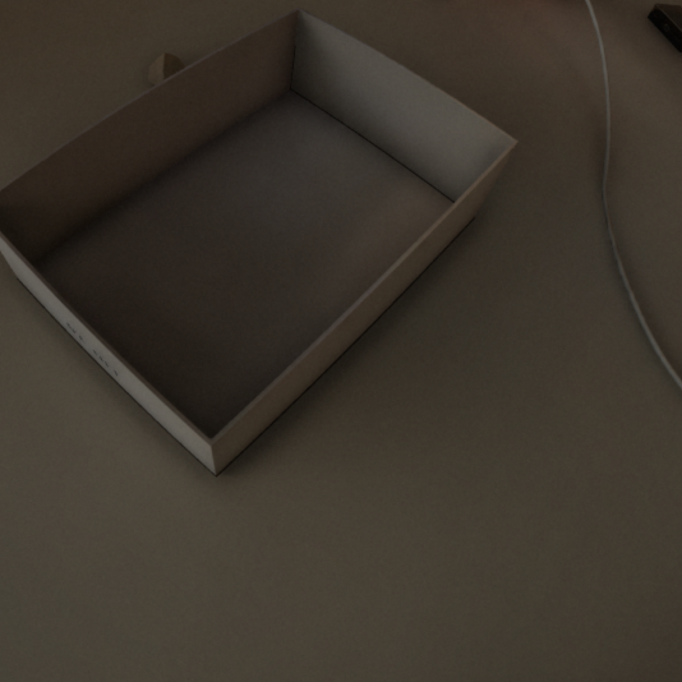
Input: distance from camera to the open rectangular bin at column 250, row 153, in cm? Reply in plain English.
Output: 23.8 centimeters or so.
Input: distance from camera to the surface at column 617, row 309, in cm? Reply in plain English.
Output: 24.2 centimeters or so.
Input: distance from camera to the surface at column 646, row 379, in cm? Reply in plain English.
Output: 23.0 centimeters or so.
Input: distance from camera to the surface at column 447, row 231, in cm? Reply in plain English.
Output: 20.8 centimeters or so.
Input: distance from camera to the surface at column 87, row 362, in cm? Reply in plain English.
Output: 19.3 centimeters or so.
